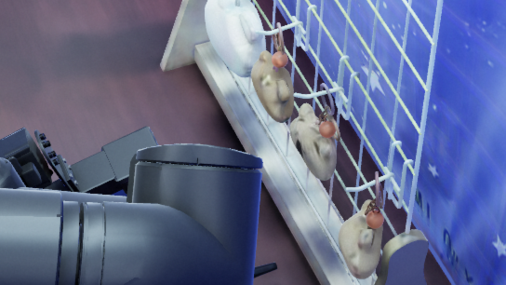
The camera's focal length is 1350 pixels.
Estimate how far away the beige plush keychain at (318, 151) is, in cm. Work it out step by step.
Physical span: about 7.3 cm
Opposite edges: (308, 103), (325, 180)
Span in pixels = sqrt((325 - 308)^2 + (180 - 103)^2) = 79 px
Depth = focal length * physical span / span in pixels = 1350 * 7.3 / 79 = 124.7 cm
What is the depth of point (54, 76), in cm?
153.1
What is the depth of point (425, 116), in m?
1.07
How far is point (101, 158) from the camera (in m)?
1.14
